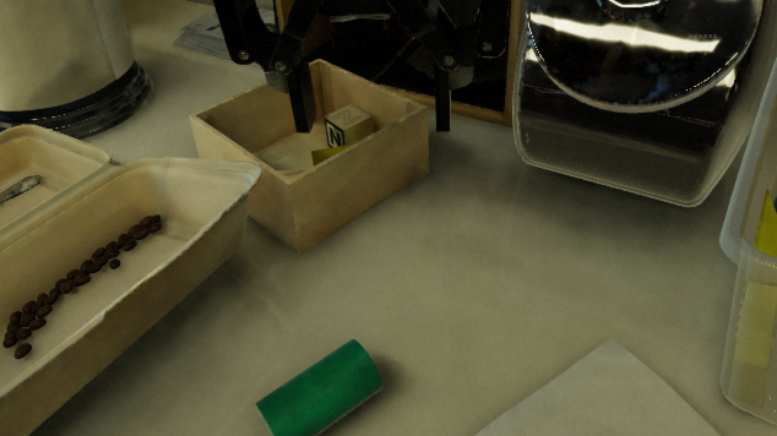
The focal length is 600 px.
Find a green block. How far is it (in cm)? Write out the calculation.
Location: (321, 408)
Opposite edges: (268, 431), (373, 361)
Apparent size = √((373 - 268)² + (431 - 361)²) = 126 px
True size ≈ 6.0 cm
Depth = focal length · true size / apparent size = 600 · 6.0 / 126 = 28.6 cm
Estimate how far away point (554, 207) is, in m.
0.44
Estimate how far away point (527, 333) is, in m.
0.35
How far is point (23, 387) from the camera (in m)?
0.27
